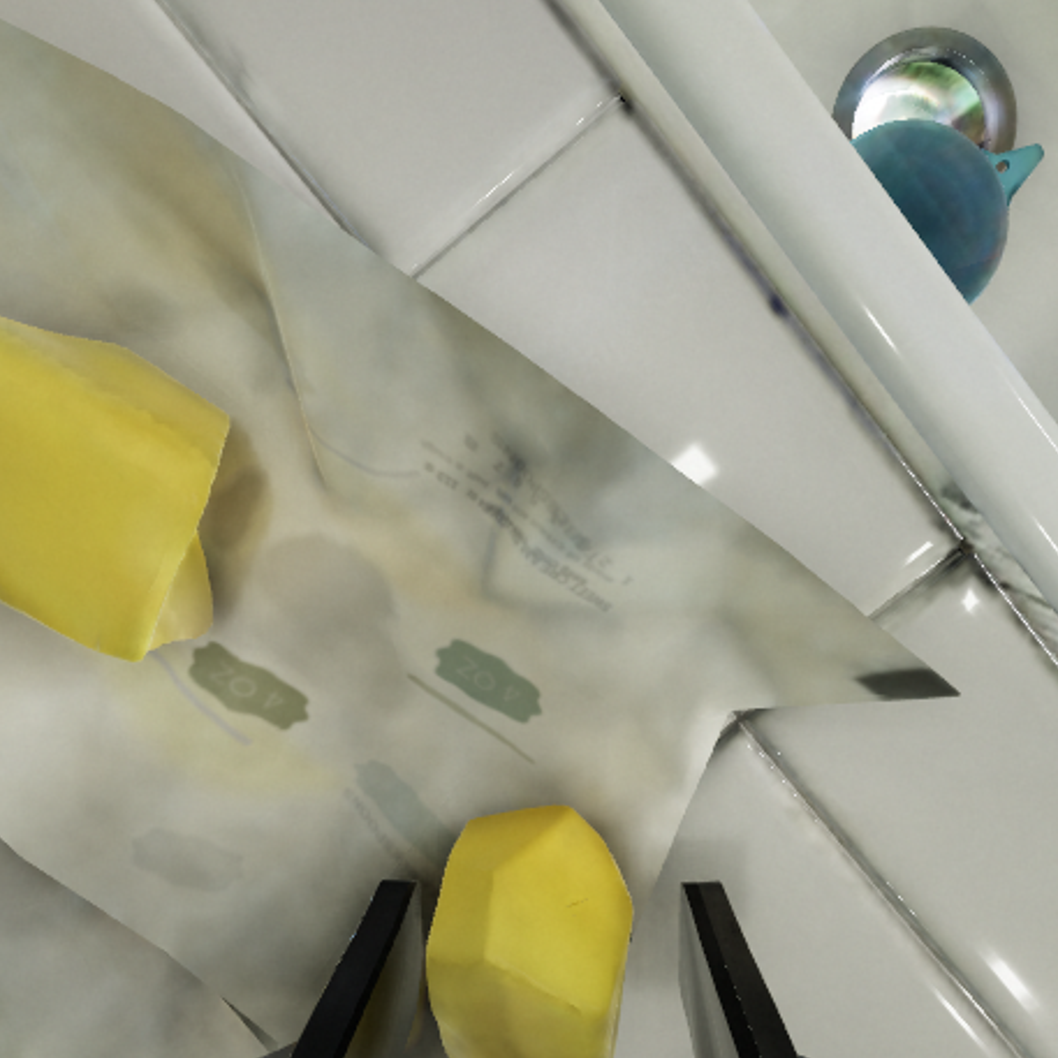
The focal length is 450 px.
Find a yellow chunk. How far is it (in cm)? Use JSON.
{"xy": [549, 936], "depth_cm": 6.6}
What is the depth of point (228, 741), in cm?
8.5
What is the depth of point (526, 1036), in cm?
6.3
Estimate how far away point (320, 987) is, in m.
0.080
